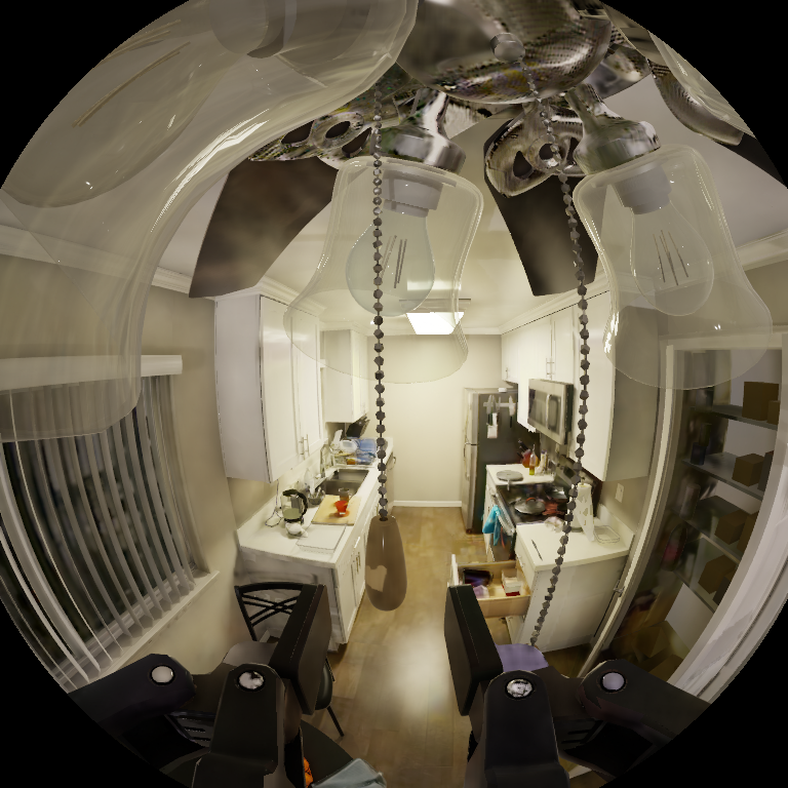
> Along the approach direction, how far is the point at x=566, y=132 past the fingertips in m? A rough figure will do.
0.07m
> How far is the point at x=294, y=135 from my fingertips in m? A rough figure will do.
0.29m
> How far must the jaws travel forward to reach the level of the point at x=503, y=186 in m? A rough figure will do.
0.15m
> how much to nudge the hand left or right for the point at x=566, y=132
(Unit: m) A rough figure will do.
Right: 0.14m
